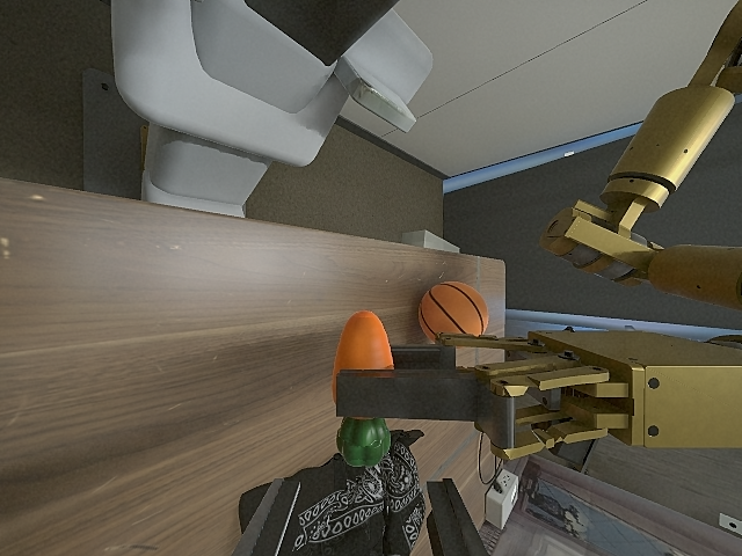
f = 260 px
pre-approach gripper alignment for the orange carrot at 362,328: Left by 0.002m; up by 0.072m.
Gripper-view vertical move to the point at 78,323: Up.
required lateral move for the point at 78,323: Left.
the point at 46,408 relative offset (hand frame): Left by 0.213m; up by 0.015m; forward by 0.050m.
